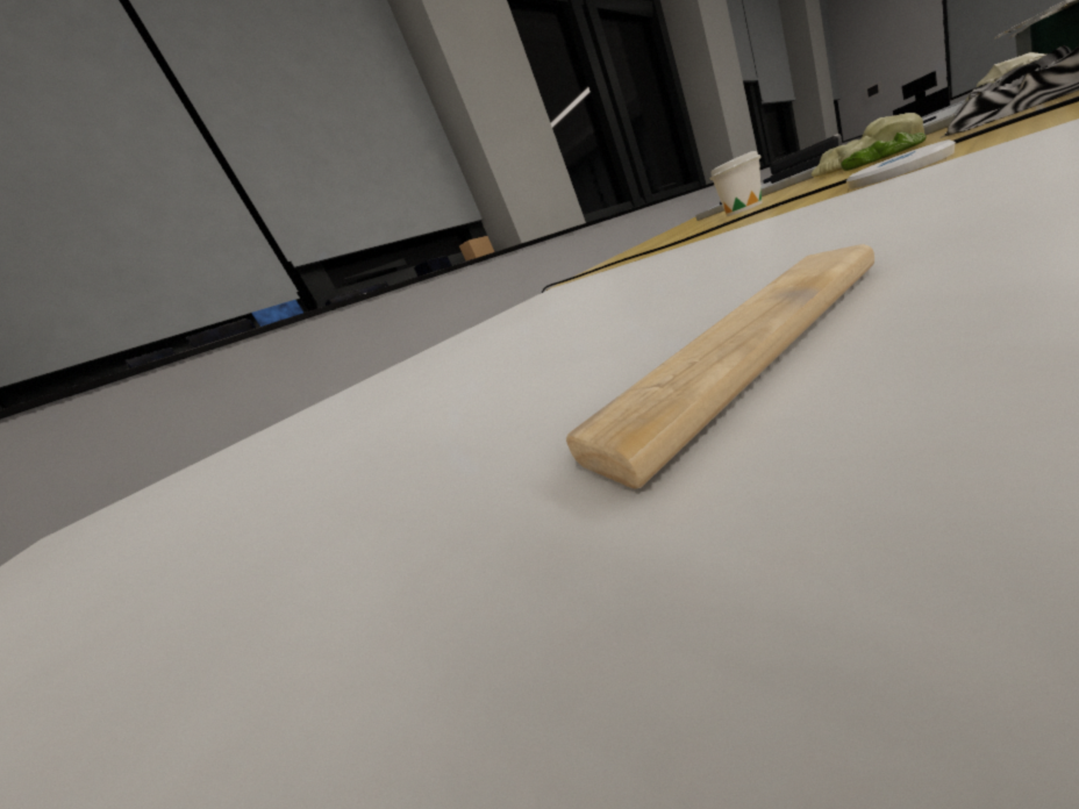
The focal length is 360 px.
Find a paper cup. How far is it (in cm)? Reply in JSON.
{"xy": [744, 194], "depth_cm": 59.1}
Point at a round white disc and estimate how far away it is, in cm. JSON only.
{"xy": [864, 179], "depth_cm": 33.5}
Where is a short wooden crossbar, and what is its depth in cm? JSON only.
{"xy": [657, 406], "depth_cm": 8.3}
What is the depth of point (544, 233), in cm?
174.3
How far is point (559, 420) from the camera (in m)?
0.125
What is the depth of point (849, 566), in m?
0.047
